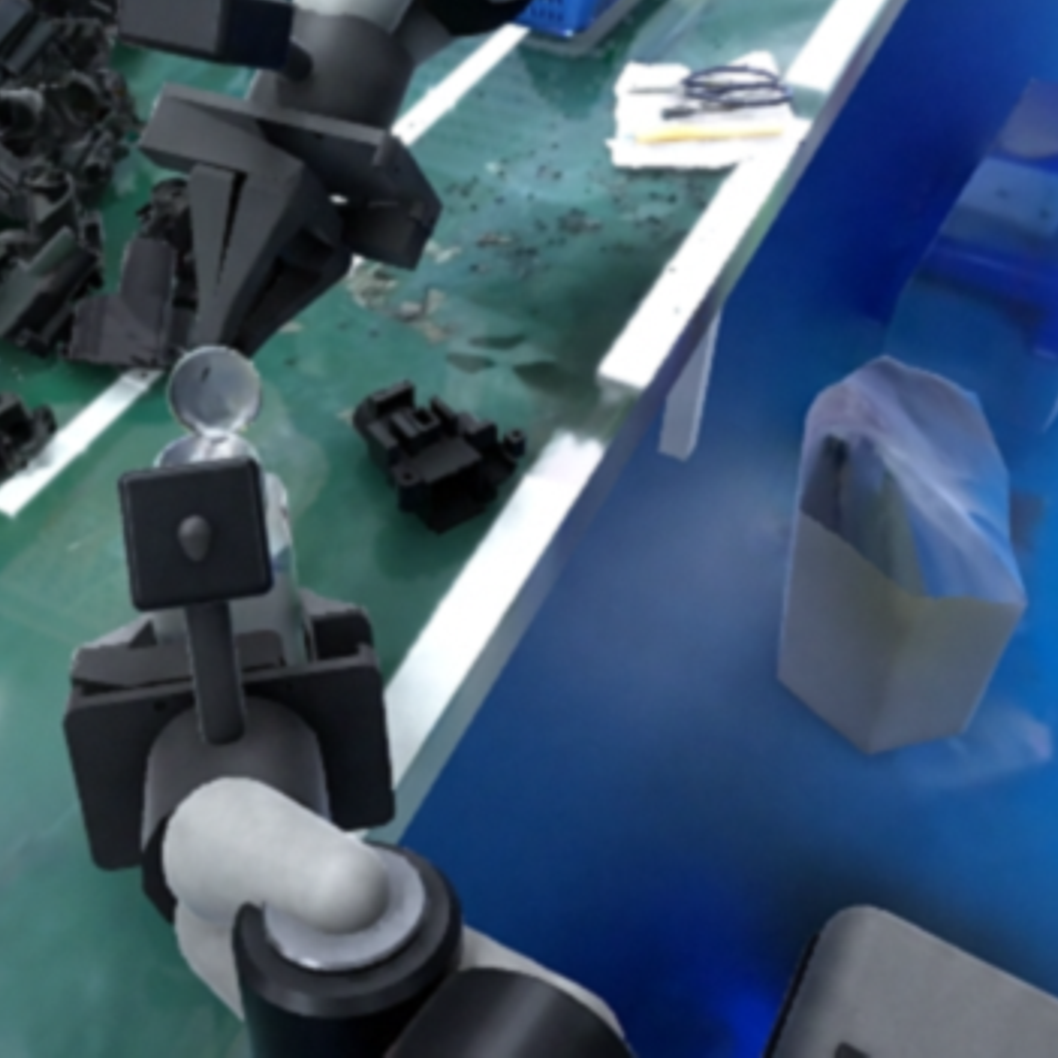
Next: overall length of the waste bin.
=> 40.8 cm.
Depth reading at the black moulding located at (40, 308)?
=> 68.3 cm.
